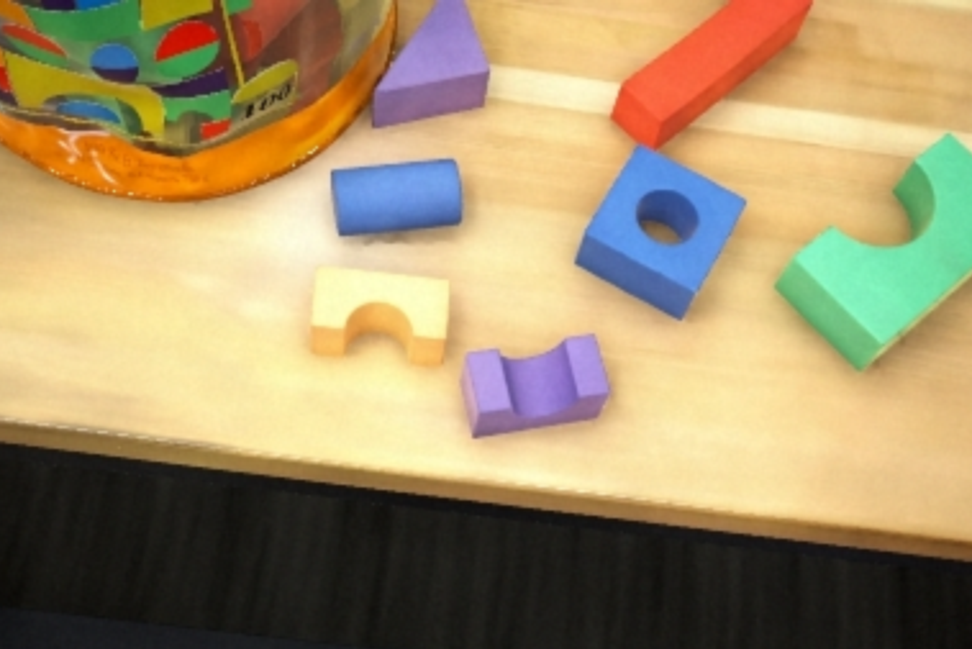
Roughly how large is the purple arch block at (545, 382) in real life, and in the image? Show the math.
Actual span ≈ 8.2 cm
Opposite edges: (461, 397), (604, 373)
Span in the image = √((604 − 461)² + (397 − 373)²) = 145 px
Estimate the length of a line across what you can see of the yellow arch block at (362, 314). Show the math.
Actual span ≈ 7.6 cm
Opposite edges: (313, 309), (448, 323)
Span in the image = √((448 − 313)² + (323 − 309)²) = 136 px
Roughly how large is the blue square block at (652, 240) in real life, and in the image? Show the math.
Actual span ≈ 8.5 cm
Opposite edges: (625, 292), (692, 169)
Span in the image = √((692 − 625)² + (292 − 169)²) = 140 px
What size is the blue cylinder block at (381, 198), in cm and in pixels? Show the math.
Actual span ≈ 7.5 cm
Opposite edges: (333, 203), (461, 191)
Span in the image = √((461 − 333)² + (203 − 191)²) = 129 px
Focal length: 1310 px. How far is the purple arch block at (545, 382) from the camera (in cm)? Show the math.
Distance = focal length × actual span ÷ span in the image = 1310 × 8.2 ÷ 145 = 74.1 cm
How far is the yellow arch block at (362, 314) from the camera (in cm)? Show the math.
Distance = focal length × actual span ÷ span in the image = 1310 × 7.6 ÷ 136 = 73.2 cm
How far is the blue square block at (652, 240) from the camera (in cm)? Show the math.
Distance = focal length × actual span ÷ span in the image = 1310 × 8.5 ÷ 140 = 79.5 cm
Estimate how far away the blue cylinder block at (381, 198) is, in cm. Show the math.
Distance = focal length × actual span ÷ span in the image = 1310 × 7.5 ÷ 129 = 76.2 cm
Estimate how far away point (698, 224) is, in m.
0.783
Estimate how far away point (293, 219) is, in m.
0.792
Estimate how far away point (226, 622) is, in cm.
171.9
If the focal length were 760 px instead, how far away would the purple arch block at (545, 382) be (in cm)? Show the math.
Distance = focal length × actual span ÷ span in the image = 760 × 8.2 ÷ 145 = 43.0 cm
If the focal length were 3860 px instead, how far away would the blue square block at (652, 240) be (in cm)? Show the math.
Distance = focal length × actual span ÷ span in the image = 3860 × 8.5 ÷ 140 = 234.4 cm
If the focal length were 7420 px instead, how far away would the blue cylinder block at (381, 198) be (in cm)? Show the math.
Distance = focal length × actual span ÷ span in the image = 7420 × 7.5 ÷ 129 = 431.4 cm
